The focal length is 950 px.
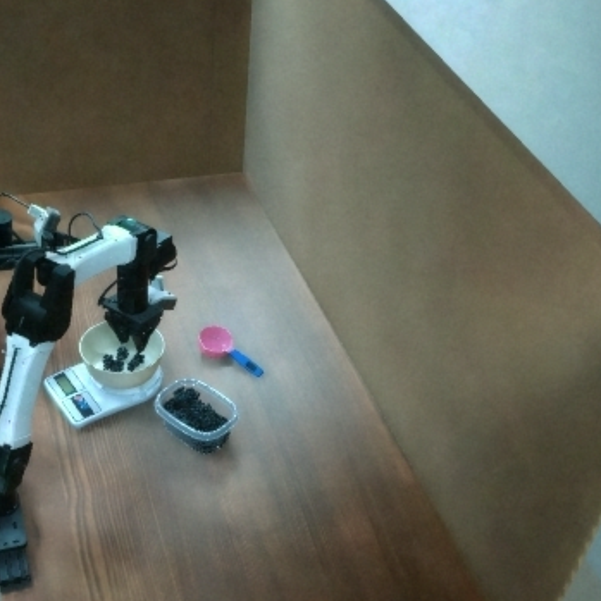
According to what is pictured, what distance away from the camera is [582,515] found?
1363mm

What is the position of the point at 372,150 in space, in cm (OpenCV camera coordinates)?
(14.2, -29.4, 188.1)

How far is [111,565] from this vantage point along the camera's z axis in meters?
1.656

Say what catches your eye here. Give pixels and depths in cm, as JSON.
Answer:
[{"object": "pink scoop", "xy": [216, 343], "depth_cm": 212.3}, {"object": "white kitchen scale", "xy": [68, 388], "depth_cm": 196.3}, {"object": "clear plastic container", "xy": [231, 414], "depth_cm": 188.7}]

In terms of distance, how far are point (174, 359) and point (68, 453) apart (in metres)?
0.338

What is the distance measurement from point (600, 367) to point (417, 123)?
0.609m

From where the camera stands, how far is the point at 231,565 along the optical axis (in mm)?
1675

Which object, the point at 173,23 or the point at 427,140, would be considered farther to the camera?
the point at 173,23

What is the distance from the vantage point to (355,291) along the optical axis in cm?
206.2

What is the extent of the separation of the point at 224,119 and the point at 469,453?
51.32 inches

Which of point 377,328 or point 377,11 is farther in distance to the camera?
point 377,328

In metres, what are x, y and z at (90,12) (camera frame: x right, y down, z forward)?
(-0.495, -0.679, 2.318)

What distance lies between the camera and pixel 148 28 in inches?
94.02

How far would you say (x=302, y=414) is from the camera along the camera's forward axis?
1.985 metres

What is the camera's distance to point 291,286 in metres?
2.323

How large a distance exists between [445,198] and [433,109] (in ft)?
0.501

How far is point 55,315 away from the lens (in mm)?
1544

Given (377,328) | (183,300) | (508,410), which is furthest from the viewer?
(183,300)
